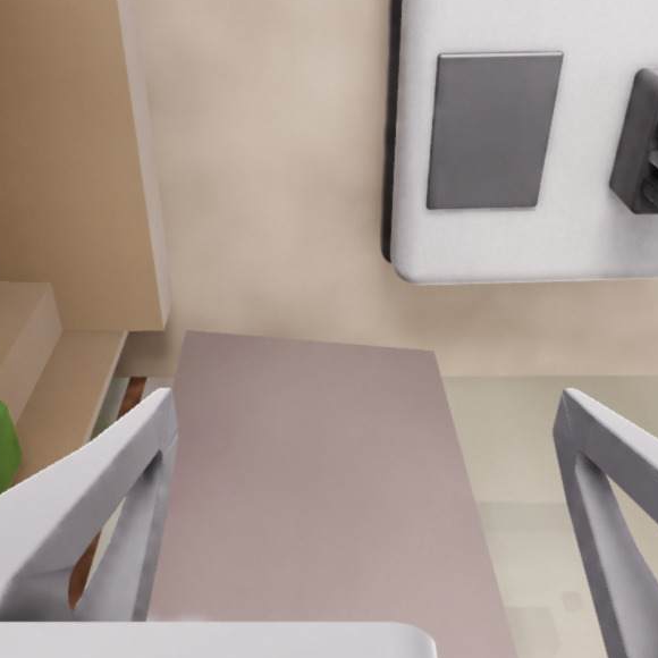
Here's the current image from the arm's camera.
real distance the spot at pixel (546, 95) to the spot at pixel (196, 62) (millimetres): 491
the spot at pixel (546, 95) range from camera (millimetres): 811
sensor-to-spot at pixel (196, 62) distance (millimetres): 963
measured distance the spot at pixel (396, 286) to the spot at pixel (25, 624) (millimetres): 1135
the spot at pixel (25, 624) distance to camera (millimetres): 77
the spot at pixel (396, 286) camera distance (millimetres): 1195
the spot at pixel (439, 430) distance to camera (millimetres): 987
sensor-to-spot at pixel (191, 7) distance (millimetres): 921
